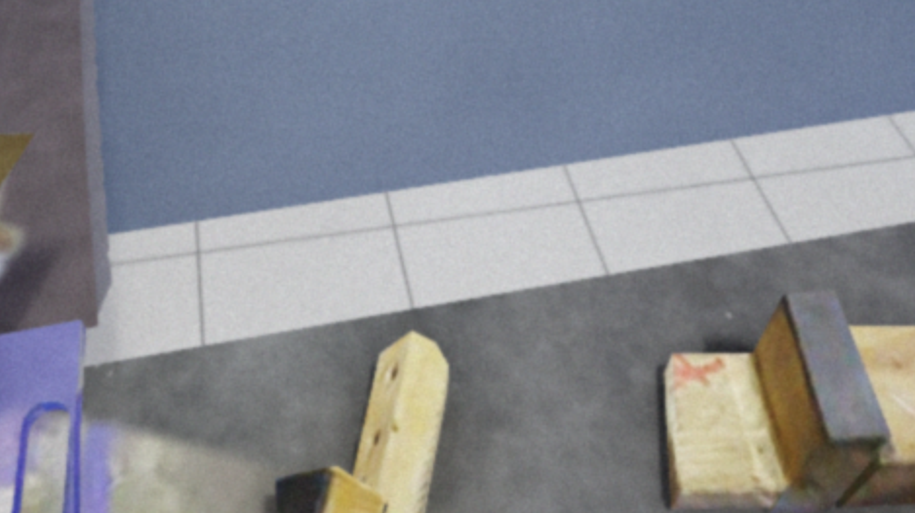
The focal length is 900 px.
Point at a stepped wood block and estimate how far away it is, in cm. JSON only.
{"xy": [898, 426], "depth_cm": 23.7}
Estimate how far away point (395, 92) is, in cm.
130.0
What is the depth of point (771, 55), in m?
1.42
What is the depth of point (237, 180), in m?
1.36
